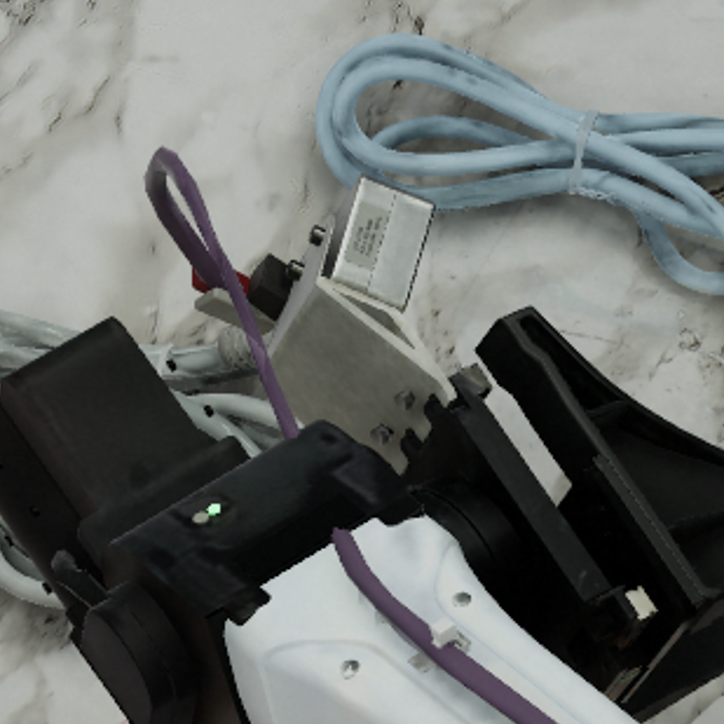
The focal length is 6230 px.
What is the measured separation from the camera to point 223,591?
5.196ft

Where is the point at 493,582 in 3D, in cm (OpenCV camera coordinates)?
(3.6, 6.0, 170.8)

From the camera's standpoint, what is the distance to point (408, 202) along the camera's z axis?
1.75m

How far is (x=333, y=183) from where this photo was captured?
206.0 cm

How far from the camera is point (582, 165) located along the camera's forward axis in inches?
80.50

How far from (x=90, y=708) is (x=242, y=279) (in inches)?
8.64

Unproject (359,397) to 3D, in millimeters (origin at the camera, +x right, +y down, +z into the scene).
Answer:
(-1, 10, 1747)

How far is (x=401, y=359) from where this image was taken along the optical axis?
5.663 feet

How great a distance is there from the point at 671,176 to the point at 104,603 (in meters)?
0.45

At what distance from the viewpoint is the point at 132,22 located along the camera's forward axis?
210.0 centimetres

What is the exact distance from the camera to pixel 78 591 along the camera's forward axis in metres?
1.63

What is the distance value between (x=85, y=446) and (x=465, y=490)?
11.3cm

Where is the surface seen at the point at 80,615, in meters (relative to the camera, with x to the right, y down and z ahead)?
(-0.076, 0.068, 1.689)

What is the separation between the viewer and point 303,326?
174.1 cm

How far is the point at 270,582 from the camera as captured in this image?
158.3 centimetres
